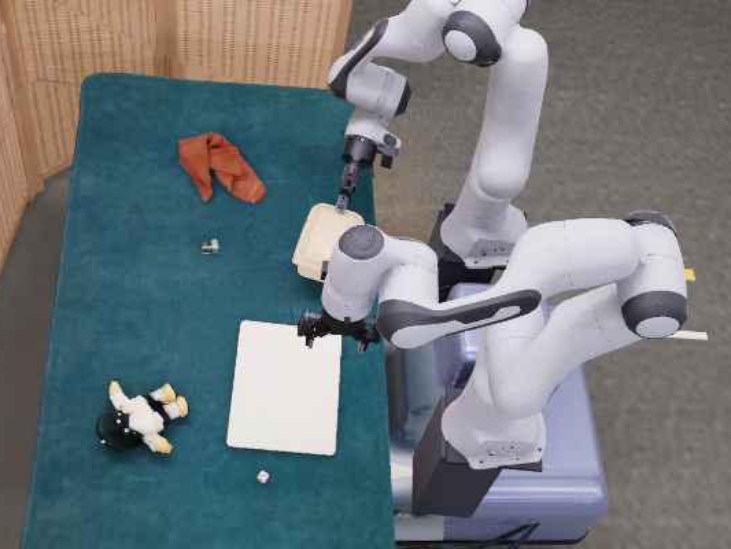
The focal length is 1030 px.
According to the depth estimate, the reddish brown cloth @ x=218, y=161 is 244 centimeters from the camera.
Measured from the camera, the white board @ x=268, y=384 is 216 centimeters away.
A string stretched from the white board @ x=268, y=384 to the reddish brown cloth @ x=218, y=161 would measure 59 centimeters.
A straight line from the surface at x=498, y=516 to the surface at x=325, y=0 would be 154 centimeters long.
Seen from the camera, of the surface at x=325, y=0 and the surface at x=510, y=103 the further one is the surface at x=325, y=0.
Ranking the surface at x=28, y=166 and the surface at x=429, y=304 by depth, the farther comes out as the surface at x=28, y=166.
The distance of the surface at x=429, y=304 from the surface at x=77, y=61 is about 175 centimeters.
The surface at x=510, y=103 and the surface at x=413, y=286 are 56 centimeters apart.
